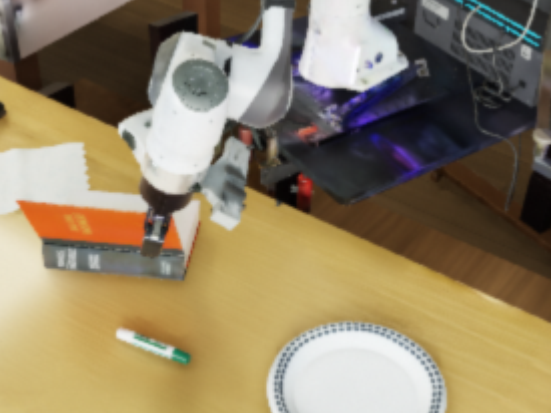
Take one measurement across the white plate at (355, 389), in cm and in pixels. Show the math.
Actual size ≈ 26.1 cm
Opposite edges: (268, 394), (446, 394)
Apparent size = 446 - 268 = 178 px
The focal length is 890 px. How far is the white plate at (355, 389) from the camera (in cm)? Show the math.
Distance = focal length * actual size / apparent size = 890 * 26.1 / 178 = 130.5 cm
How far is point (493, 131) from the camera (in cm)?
171.9
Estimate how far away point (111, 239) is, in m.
1.414
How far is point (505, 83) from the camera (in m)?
1.822
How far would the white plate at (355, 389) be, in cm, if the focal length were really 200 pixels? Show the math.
Distance = focal length * actual size / apparent size = 200 * 26.1 / 178 = 29.3 cm
